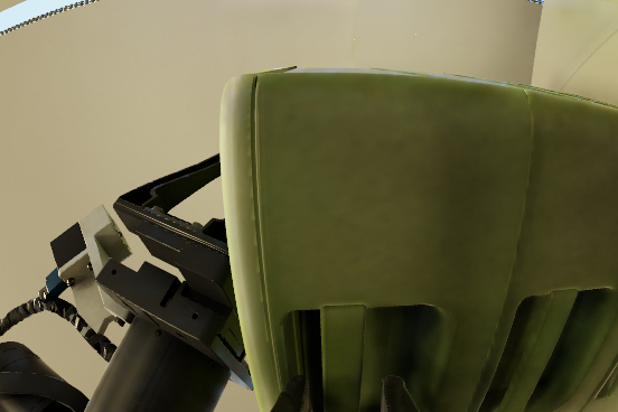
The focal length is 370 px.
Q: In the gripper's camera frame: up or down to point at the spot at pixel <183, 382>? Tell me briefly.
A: Down, in the camera frame.
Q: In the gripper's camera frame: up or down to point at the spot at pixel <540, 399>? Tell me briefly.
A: Down, in the camera frame.
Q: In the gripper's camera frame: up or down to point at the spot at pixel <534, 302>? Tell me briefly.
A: Up, in the camera frame.
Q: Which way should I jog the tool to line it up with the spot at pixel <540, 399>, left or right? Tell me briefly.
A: From what I can see, right.
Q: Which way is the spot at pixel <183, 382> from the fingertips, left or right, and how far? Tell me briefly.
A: 70 millimeters to the left.
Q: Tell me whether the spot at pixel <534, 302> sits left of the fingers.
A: no
